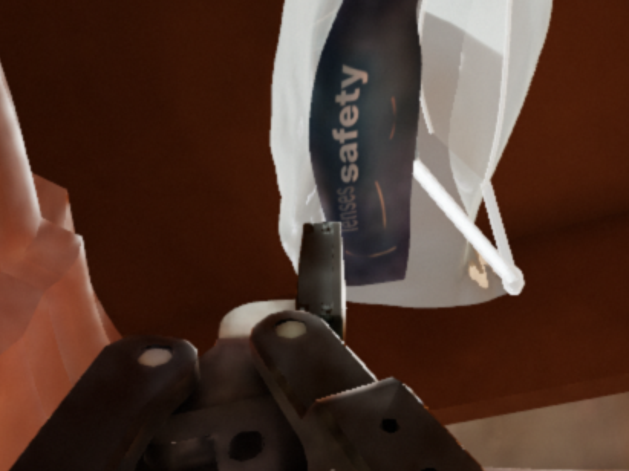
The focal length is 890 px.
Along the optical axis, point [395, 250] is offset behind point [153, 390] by 5.5 inches.
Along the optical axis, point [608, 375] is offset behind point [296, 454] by 5.2 inches.
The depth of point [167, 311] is 13.9 inches.
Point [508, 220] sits 12.2 inches from the camera.
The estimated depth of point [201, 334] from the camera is 13.6 inches.
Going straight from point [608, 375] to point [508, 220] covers 2.9 inches.
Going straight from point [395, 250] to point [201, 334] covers 4.7 inches.
